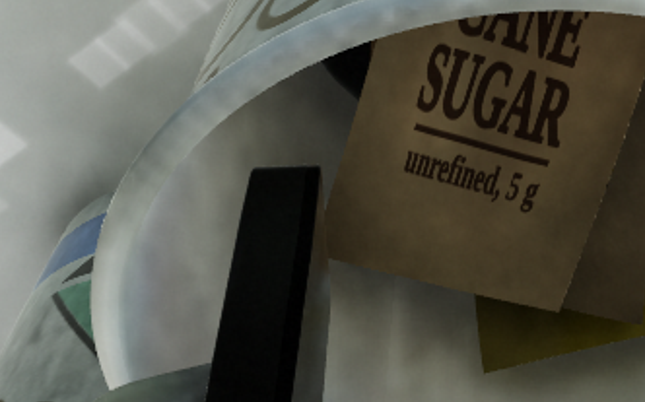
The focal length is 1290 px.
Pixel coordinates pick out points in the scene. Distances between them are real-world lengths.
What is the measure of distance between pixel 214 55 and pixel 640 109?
0.190 feet

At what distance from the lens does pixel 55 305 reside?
246mm

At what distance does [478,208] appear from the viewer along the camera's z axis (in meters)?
0.162

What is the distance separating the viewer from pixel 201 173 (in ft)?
0.515

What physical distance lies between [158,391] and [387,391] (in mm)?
64

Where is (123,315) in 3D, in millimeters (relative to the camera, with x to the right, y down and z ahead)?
(-20, 11, 131)

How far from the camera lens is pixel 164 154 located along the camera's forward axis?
11.5 cm

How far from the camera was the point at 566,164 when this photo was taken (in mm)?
158

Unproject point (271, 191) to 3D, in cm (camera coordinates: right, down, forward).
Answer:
(-0.5, -0.1, 12.8)

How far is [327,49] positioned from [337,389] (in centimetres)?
7.4

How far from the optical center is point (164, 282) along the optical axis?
14.5 centimetres

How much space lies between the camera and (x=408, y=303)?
18.4cm

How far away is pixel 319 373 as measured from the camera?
12.9 centimetres

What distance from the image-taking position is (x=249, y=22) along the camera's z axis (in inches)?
5.01

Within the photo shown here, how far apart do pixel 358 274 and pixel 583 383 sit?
0.114ft

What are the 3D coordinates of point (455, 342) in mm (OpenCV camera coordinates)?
(19, 20, 182)

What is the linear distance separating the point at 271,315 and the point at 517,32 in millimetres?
57
